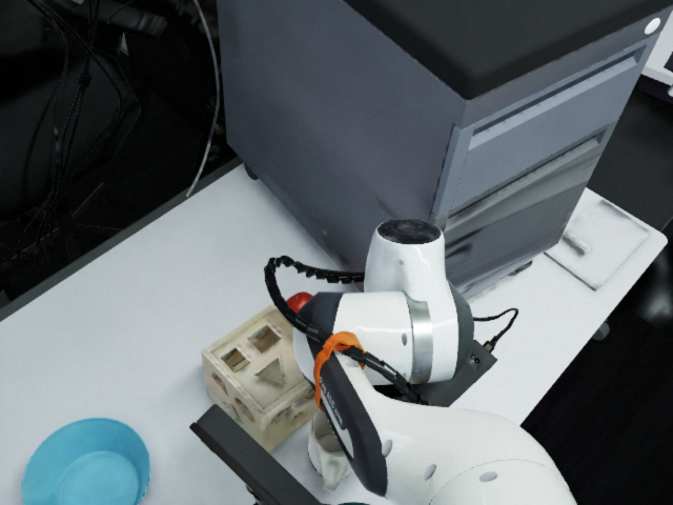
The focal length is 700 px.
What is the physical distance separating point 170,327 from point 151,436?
20.0cm

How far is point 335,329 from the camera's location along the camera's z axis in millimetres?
676

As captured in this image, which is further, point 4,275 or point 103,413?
point 4,275

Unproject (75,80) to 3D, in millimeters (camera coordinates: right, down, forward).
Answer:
(-708, -466, 1903)

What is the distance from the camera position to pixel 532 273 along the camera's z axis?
1.359 meters

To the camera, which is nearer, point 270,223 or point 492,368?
point 492,368

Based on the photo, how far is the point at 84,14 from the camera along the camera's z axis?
1834mm

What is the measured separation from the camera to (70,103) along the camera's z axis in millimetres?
1852

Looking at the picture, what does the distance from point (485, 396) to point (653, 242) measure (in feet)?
1.752

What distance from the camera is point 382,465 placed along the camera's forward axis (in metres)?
0.531

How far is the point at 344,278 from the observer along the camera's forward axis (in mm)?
852

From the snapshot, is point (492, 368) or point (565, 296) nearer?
point (492, 368)

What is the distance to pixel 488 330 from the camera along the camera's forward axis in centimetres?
126.8

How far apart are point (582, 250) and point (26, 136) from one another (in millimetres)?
1354

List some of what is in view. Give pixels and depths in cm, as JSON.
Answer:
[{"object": "shape sorter lid", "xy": [290, 374], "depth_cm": 103.2}]

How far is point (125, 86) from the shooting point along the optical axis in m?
1.907

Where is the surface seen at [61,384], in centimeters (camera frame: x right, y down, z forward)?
(-44.7, 21.5, 114.3)

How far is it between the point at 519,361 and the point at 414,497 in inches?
30.50
